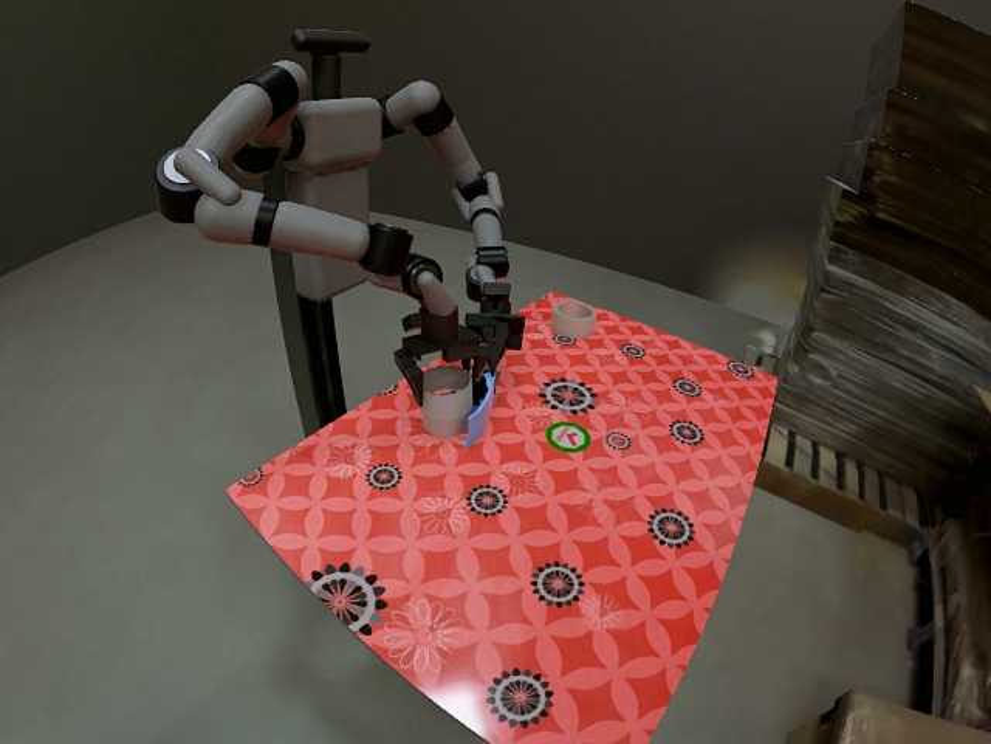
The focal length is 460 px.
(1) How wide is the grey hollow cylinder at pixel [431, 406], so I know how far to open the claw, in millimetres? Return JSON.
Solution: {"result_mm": 73}
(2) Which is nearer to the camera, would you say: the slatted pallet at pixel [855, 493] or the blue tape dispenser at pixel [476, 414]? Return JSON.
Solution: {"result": "blue tape dispenser"}
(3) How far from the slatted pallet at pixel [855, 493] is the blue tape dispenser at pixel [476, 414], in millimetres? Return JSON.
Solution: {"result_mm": 1717}
